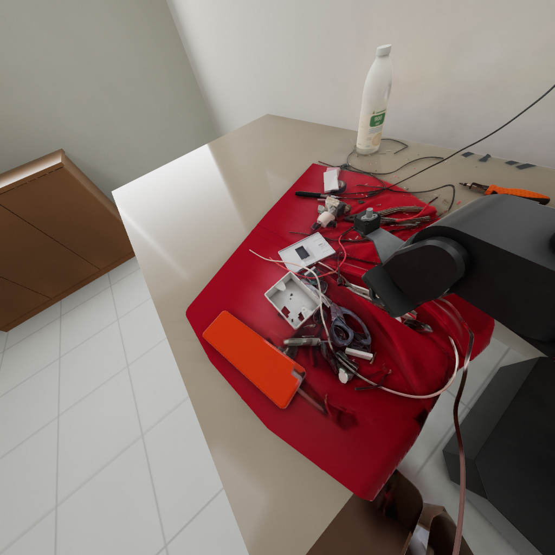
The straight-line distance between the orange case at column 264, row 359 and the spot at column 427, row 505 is 69.4 cm.
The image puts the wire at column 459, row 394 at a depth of 28.0 cm.
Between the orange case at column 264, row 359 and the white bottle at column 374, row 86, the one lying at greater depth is the white bottle.
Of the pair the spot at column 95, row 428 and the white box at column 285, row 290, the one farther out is the spot at column 95, row 428.
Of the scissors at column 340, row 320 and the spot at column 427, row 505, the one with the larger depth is the spot at column 427, row 505.
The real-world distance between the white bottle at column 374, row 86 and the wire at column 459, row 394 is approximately 85.1 cm.
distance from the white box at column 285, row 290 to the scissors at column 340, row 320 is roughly 13.5 cm
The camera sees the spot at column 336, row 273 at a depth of 45.6 cm.
